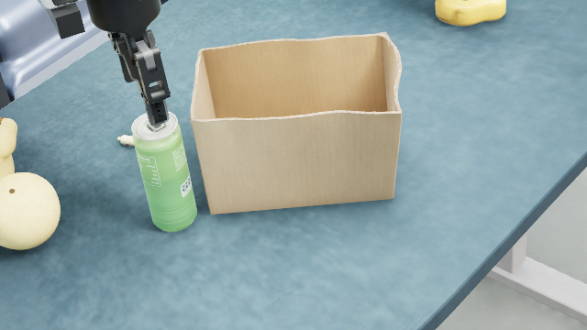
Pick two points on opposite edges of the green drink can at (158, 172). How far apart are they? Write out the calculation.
Actual size ~ 5.4 cm
Edges: (142, 176), (187, 166)
Size in pixels = sqrt((187 - 142)**2 + (176 - 166)**2) = 46 px
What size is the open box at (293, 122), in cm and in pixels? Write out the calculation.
Actual size ~ 23.5 cm
Edges: (192, 131), (401, 113)
Size in pixels = sqrt((401 - 192)**2 + (131 - 113)**2) = 210 px
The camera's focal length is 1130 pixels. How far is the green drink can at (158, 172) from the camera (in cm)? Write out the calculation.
Depth = focal length * actual size / size in pixels = 1130 * 5.4 / 46 = 132.7 cm
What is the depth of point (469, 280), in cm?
125.0
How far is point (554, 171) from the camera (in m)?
1.36
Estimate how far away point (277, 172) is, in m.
1.32
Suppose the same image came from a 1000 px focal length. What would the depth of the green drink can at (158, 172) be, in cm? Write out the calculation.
Depth = focal length * actual size / size in pixels = 1000 * 5.4 / 46 = 117.4 cm
